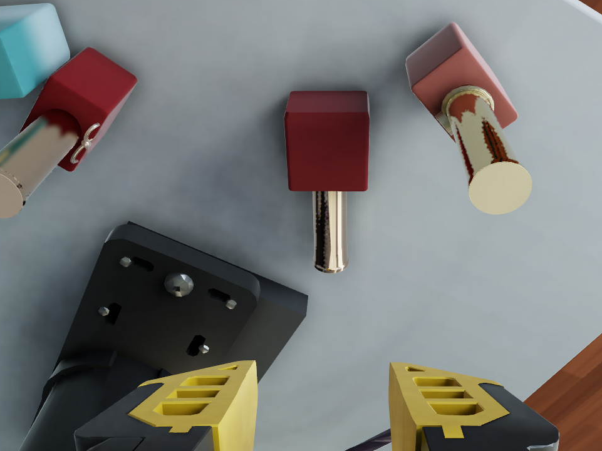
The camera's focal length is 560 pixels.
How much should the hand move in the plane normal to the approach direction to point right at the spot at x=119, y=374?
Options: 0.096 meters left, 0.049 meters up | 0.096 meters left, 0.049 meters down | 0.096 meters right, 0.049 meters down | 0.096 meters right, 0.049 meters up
0.096 meters left, 0.049 meters down
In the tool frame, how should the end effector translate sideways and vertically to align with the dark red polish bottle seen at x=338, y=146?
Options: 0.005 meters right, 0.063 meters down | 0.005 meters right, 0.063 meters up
0.005 meters right, 0.063 meters up
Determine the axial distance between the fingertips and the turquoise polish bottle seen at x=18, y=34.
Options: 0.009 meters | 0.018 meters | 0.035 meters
0.035 meters
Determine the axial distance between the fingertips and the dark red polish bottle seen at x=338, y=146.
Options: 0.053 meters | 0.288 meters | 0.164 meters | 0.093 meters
0.053 meters
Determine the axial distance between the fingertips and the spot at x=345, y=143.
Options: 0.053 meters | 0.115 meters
0.053 meters
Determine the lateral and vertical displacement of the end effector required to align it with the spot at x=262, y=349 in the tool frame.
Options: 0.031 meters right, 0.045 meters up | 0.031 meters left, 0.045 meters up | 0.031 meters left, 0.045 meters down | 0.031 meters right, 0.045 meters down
0.031 meters left, 0.045 meters down
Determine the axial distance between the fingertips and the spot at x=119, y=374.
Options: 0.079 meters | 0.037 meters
0.079 meters
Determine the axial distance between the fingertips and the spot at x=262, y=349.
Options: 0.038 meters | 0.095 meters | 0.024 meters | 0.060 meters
0.095 meters
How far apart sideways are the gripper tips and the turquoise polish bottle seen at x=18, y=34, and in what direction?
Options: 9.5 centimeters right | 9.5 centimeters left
9.5 centimeters left
